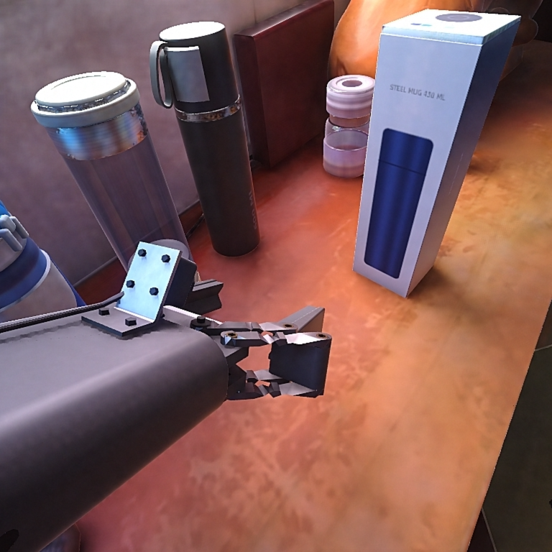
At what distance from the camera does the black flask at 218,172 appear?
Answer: approx. 35.7 cm
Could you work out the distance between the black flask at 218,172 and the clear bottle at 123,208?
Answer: approx. 11.3 cm
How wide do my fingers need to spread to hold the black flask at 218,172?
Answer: approx. 6.3 cm
